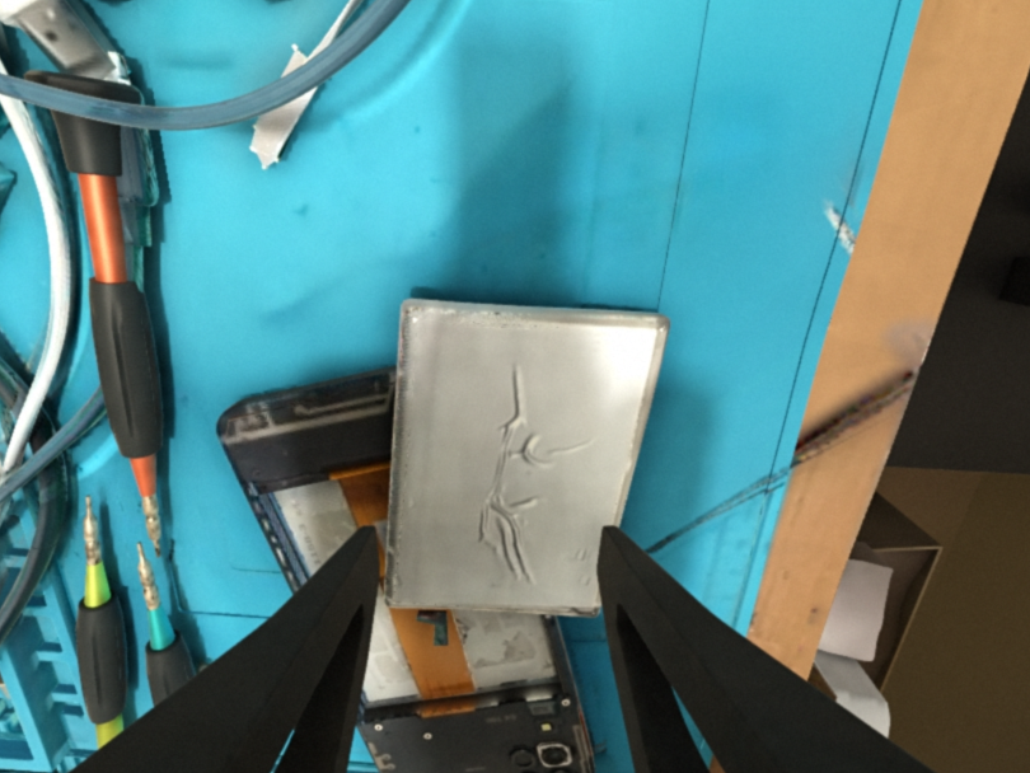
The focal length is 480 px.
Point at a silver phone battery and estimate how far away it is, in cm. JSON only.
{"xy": [534, 444], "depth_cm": 11.5}
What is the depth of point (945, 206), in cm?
10.7
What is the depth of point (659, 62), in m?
0.100
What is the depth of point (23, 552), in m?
0.147
